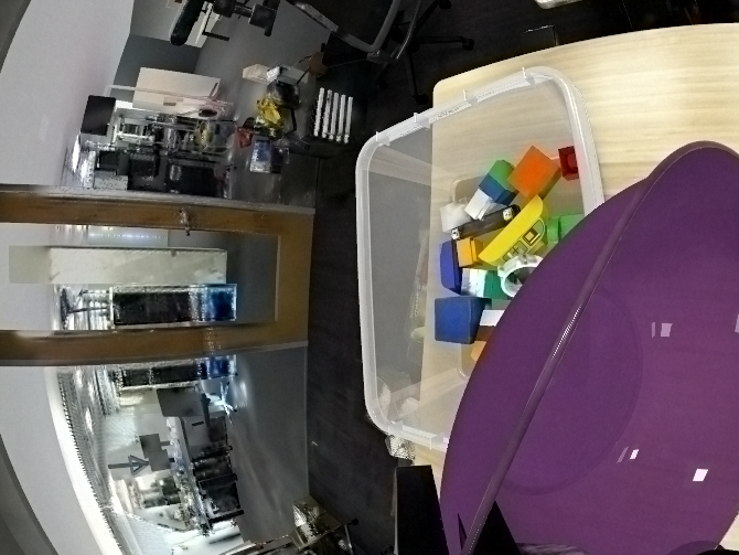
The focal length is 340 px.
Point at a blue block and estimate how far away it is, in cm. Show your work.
Location: (461, 322)
Endpoints: (463, 296), (463, 344)
Apparent size = 344 − 296 = 48 px
Real size ≈ 5.4 cm
Distance from the camera = focal length × real size ÷ apparent size = 340 × 5.4 ÷ 48 = 38.3 cm
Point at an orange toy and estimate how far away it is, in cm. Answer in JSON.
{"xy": [532, 167], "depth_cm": 32.5}
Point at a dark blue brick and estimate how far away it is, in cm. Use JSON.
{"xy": [452, 277], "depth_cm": 40.3}
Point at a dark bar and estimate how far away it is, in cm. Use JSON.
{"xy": [505, 217], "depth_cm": 35.7}
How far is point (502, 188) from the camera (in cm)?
36.3
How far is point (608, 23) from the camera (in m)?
0.923
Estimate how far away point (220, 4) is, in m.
0.350
